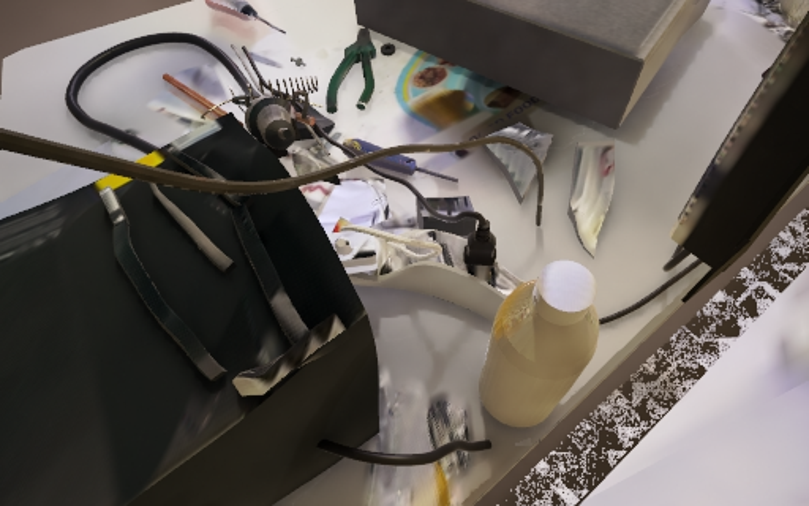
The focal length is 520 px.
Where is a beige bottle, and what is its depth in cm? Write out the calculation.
Position in the image: (547, 350)
Edges: (490, 338), (578, 377)
Size in the image = √((578 − 490)² + (377 − 338)²) = 96 px
True size ≈ 5.5 cm
Depth = focal length × true size ÷ size in the image = 520 × 5.5 ÷ 96 = 29.8 cm
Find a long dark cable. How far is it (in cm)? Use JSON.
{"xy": [30, 147], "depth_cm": 12.6}
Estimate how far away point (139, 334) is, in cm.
29.6
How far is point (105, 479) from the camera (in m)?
0.258
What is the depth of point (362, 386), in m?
0.346
